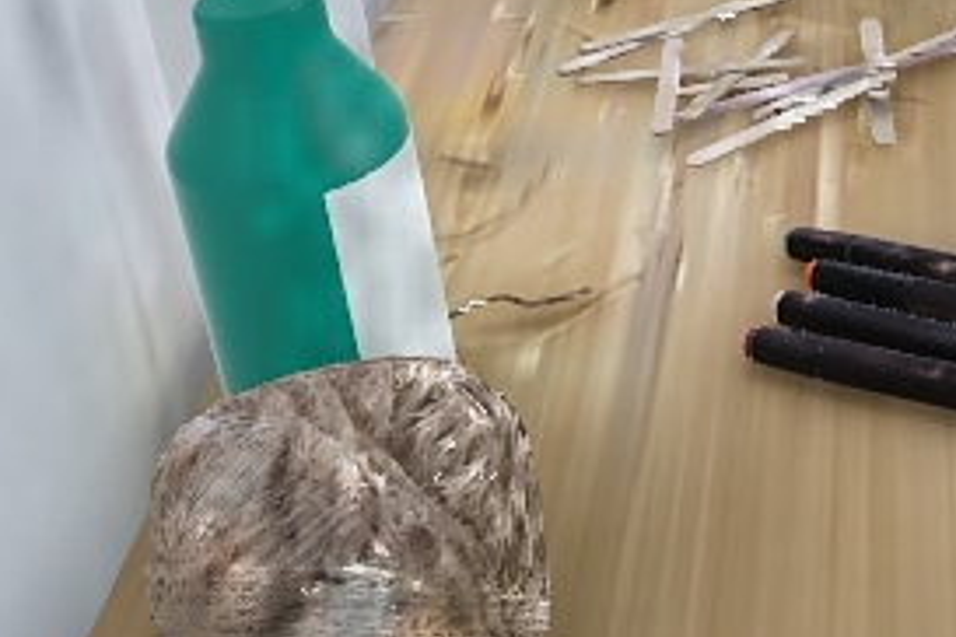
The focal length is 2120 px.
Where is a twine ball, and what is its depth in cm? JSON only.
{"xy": [358, 621], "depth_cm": 56.6}
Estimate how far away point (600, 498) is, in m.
0.741
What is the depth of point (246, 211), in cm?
69.0
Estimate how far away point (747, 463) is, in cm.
74.9
